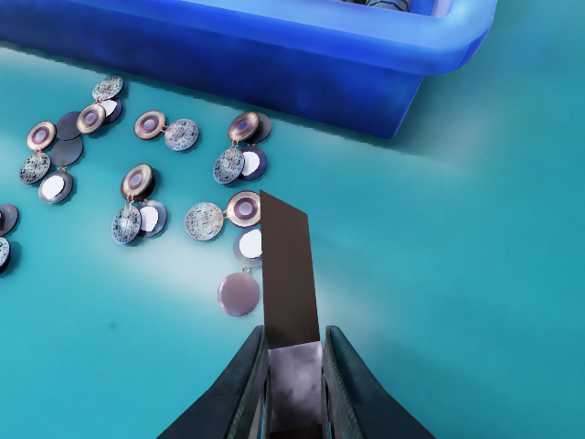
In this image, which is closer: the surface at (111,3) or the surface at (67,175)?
surface at (111,3)
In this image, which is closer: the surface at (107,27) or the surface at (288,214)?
surface at (288,214)
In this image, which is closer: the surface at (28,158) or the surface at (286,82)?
surface at (286,82)
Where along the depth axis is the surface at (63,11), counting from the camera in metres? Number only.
0.183
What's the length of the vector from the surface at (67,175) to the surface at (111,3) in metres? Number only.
0.117
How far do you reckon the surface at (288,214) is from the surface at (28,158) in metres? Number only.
0.212
